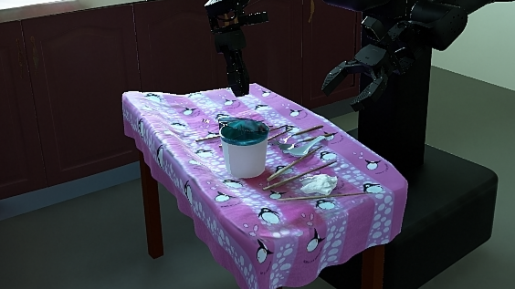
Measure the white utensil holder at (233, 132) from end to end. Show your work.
Physical span ~ 15.7 cm
Opposite edges: (243, 118), (243, 177)
Apparent span = 177 - 118 = 59 px
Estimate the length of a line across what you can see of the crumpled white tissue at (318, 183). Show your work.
Physical span ~ 8.4 cm
Opposite edges: (302, 183), (335, 185)
Apparent span = sqrt((335 - 302)**2 + (185 - 183)**2) = 33 px
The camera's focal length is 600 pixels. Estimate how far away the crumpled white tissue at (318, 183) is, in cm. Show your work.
Depth = focal length * physical span / apparent span = 600 * 8.4 / 33 = 152.7 cm
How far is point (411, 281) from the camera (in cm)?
170.4
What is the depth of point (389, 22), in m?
1.752
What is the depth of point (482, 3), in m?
1.485
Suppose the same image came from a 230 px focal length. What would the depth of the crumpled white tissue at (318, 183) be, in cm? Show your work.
Depth = focal length * physical span / apparent span = 230 * 8.4 / 33 = 58.5 cm
